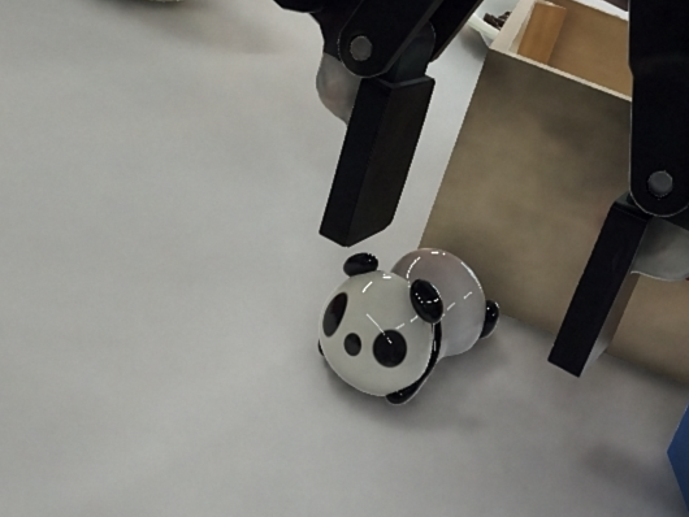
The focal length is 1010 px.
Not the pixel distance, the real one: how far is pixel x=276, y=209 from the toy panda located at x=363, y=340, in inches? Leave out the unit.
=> 3.2
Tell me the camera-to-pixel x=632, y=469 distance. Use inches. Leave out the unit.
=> 8.2
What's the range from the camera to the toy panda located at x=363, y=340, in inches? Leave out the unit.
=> 7.7
